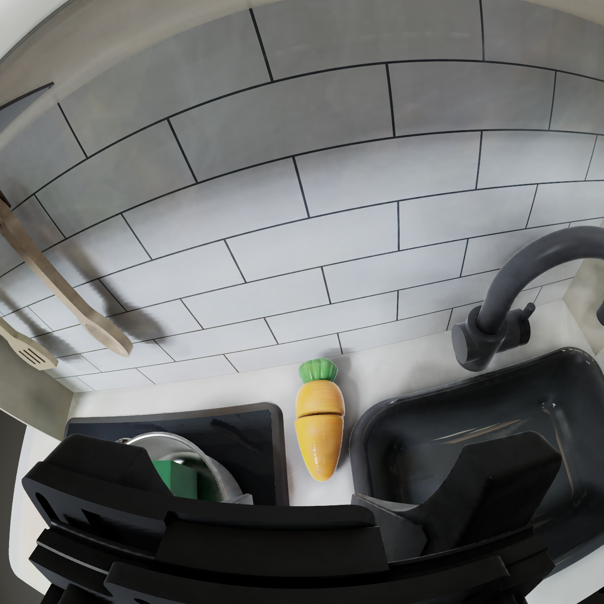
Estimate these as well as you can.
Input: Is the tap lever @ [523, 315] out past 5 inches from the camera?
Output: yep
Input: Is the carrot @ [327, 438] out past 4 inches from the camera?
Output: yep
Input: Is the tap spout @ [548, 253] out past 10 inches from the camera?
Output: nope
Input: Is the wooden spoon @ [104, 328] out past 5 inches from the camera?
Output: yep
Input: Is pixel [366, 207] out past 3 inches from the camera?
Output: yep
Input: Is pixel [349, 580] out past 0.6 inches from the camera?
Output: yep
